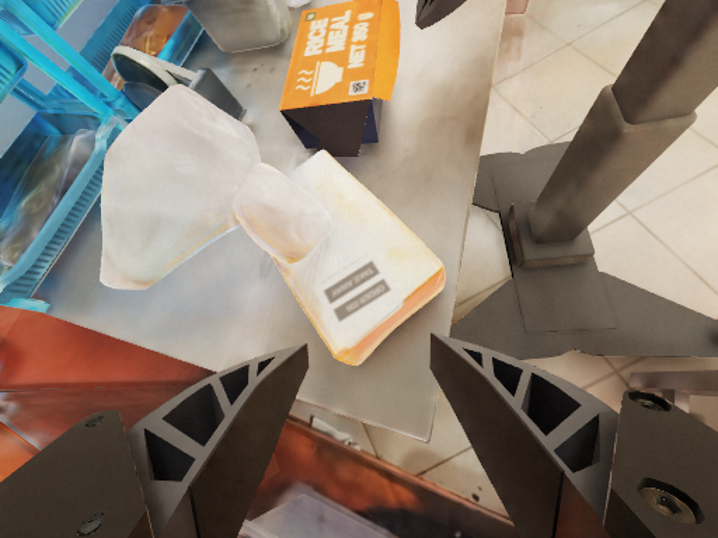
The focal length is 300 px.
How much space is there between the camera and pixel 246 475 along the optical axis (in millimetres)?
71

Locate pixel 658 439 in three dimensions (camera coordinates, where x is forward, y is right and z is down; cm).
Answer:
(4.7, 4.8, 2.7)

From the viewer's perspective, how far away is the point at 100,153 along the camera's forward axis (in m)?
0.41

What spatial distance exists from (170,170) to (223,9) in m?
0.40

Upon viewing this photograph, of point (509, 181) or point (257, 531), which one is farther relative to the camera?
point (509, 181)

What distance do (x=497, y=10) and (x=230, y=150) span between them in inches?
17.19

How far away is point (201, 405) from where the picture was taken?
79 mm

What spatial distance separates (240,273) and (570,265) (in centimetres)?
107.2

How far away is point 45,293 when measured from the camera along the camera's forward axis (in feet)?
1.38

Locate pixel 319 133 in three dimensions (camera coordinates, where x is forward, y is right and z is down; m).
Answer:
(0.338, -0.045, -0.154)

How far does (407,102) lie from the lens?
15.27 inches

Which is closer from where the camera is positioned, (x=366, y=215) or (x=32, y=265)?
(x=366, y=215)

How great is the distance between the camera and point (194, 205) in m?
0.21

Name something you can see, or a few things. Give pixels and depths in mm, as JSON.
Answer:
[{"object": "blue plastic basket rack", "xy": [49, 237], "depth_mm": 384}, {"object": "white takeaway package", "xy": [348, 282], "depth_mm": 252}, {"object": "orange food box", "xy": [348, 95], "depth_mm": 320}]

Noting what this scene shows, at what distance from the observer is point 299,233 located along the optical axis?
22.9 centimetres

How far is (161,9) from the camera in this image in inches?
21.77

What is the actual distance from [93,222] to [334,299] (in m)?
0.44

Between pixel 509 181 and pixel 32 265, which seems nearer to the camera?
pixel 32 265
